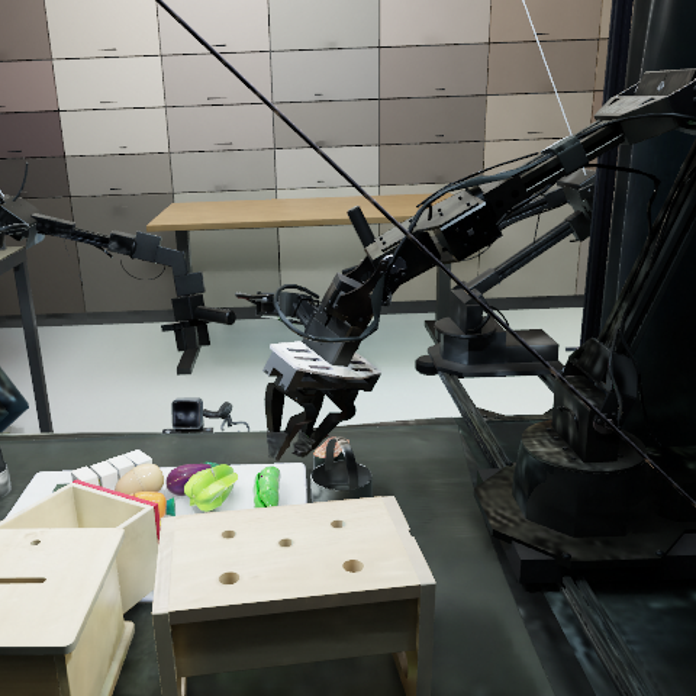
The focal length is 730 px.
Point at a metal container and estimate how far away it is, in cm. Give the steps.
Position in the image: (340, 470)
Endpoints: (313, 471), (365, 466)
Span in the image = √((365 - 313)² + (471 - 466)²) = 52 px
Real span ≈ 6.6 cm
Distance = focal length · real span / span in the image = 730 · 6.6 / 52 = 92.7 cm
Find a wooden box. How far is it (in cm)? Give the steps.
Position in the image: (218, 595)
Endpoints: (153, 595), (434, 595)
Span in the image = 434 - 153 = 281 px
Real span ≈ 20.7 cm
Distance = focal length · real span / span in the image = 730 · 20.7 / 281 = 53.8 cm
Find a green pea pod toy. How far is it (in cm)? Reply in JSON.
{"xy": [273, 496], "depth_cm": 84.8}
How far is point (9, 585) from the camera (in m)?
0.581
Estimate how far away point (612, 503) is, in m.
0.720
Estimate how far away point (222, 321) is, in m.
1.160
